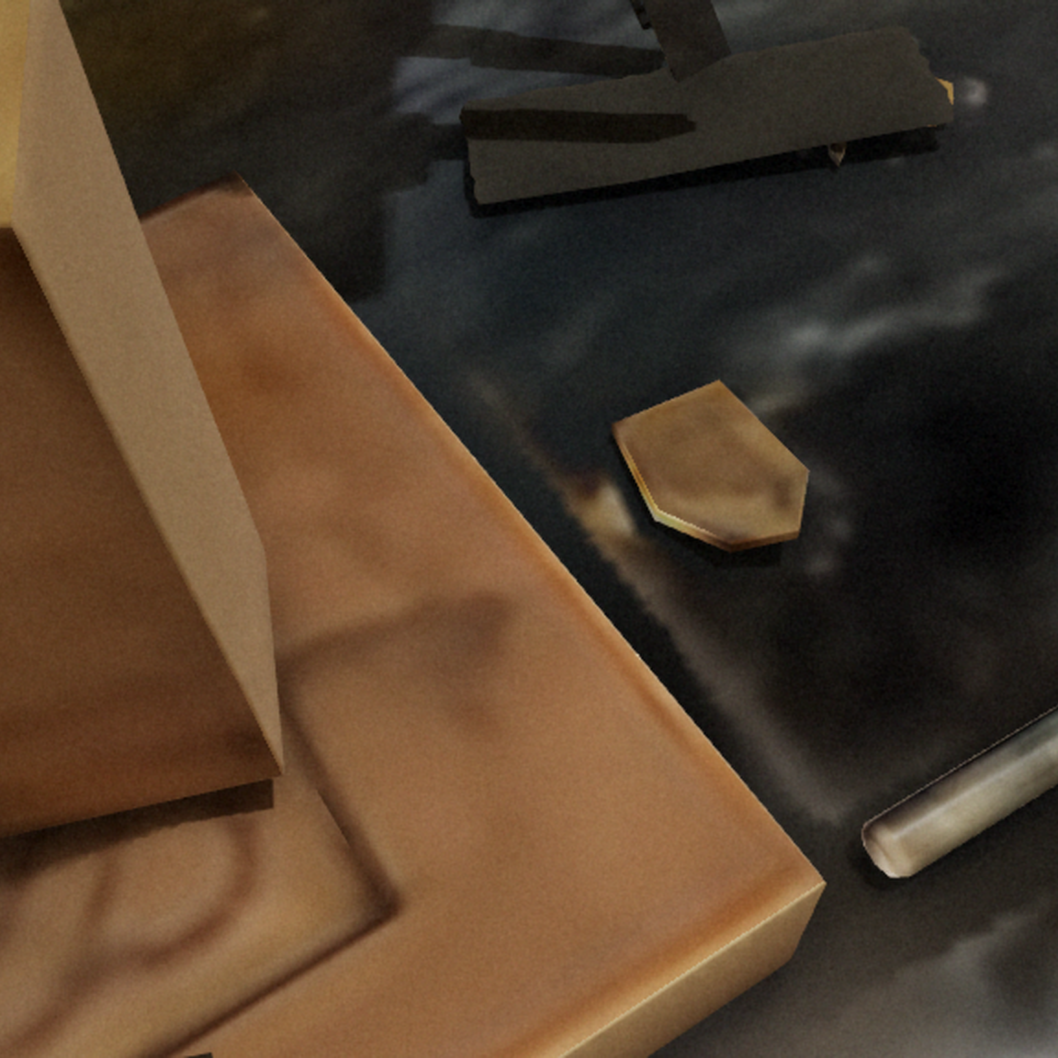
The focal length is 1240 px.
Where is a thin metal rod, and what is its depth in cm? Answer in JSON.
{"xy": [904, 851], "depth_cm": 18.0}
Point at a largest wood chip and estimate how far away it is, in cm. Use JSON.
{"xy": [669, 454], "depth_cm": 23.0}
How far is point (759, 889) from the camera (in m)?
0.15
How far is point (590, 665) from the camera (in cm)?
17.4
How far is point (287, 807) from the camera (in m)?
0.17
